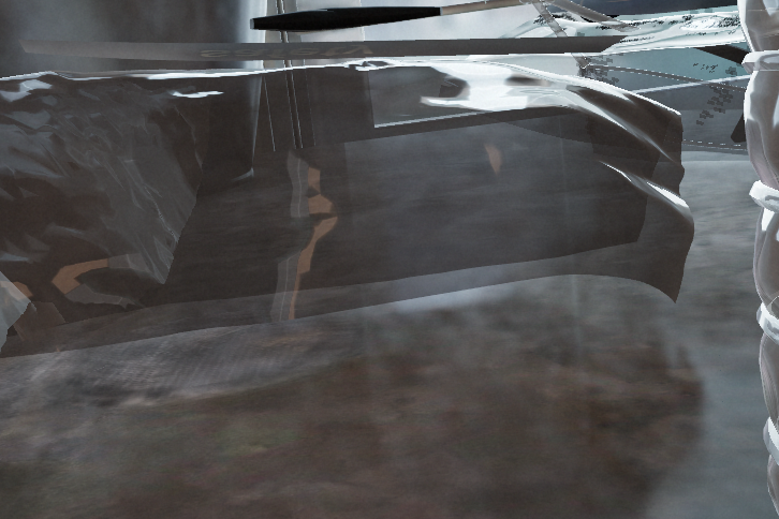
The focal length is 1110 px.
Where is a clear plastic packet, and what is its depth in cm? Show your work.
Position in the image: (377, 145)
Opposite edges: (299, 42), (322, 314)
Size in the image = √((322 - 299)² + (314 - 42)²) = 273 px
Physical size ≈ 5.1 cm
Distance = focal length × physical size / size in the image = 1110 × 5.1 / 273 = 20.7 cm
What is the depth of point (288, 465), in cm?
14.7
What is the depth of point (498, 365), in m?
0.179
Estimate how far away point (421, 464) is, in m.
0.142
